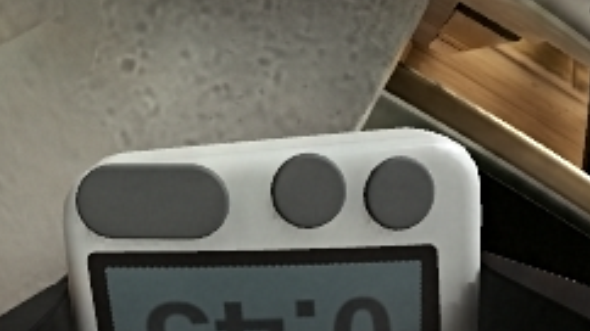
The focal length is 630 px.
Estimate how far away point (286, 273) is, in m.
0.10
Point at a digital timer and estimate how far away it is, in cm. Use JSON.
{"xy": [174, 324], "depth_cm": 10.2}
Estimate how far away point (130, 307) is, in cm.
10.2
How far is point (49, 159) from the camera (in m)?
0.20
